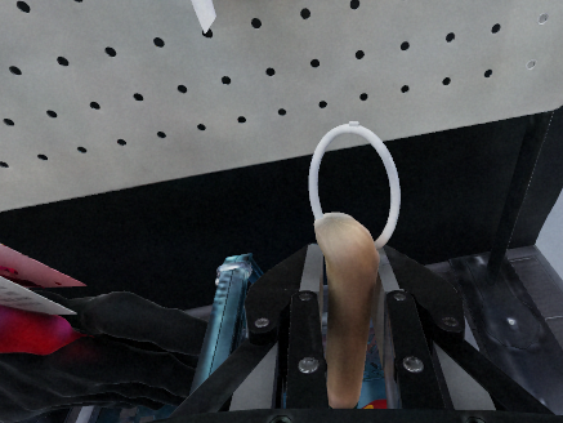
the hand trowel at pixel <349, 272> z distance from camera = 9.5 cm
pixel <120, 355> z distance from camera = 21.2 cm
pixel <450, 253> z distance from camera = 40.4 cm
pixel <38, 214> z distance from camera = 36.1 cm
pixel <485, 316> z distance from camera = 34.9 cm
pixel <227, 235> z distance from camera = 38.6 cm
